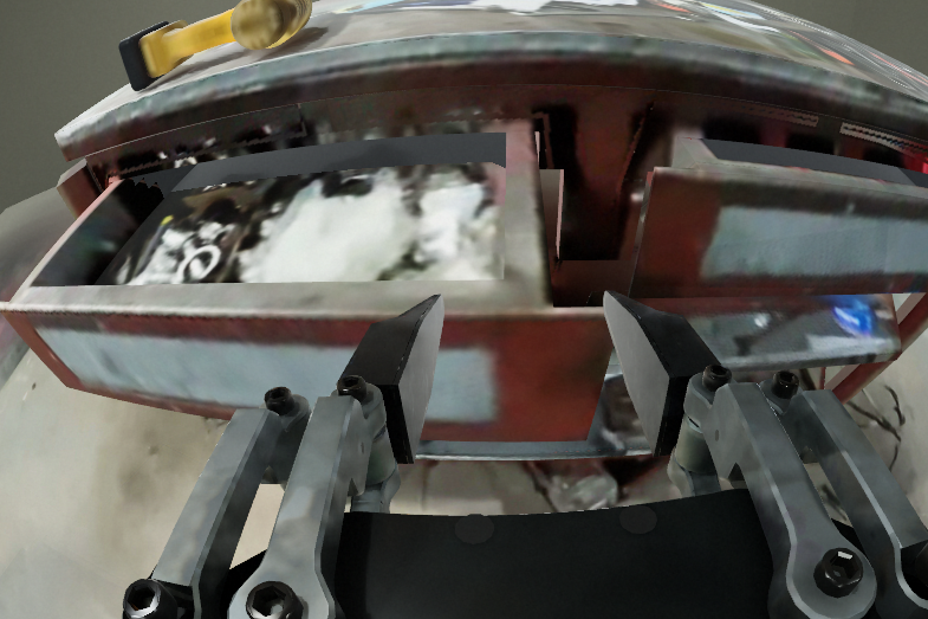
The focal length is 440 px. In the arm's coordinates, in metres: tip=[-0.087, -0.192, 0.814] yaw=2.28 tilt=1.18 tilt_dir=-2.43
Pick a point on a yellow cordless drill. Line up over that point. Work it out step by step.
Yellow cordless drill: pixel (157, 47)
Going straight down, the gripper lands at: (515, 596)
Offset right in the picture ≈ -0.325 m
Offset up in the picture ≈ 0.266 m
Picture right, in the arm's axes = (cos(yaw), sin(yaw)) = (cos(2.28), sin(2.28)) = (-0.651, 0.759)
Picture up, in the arm's axes = (-sin(yaw), cos(yaw)) = (-0.759, -0.651)
Move = offset right × picture right + offset up × picture up = -0.325 × (-0.651, 0.759) + 0.266 × (-0.759, -0.651) = (0.010, -0.420) m
Goal = tip + move = (-0.087, -0.192) + (0.010, -0.420) = (-0.077, -0.612) m
Distance to move = √(0.010² + (-0.420)²) = 0.420 m
Lined up already (within 0.02 m)? 0.420 ≥ 0.02, so no
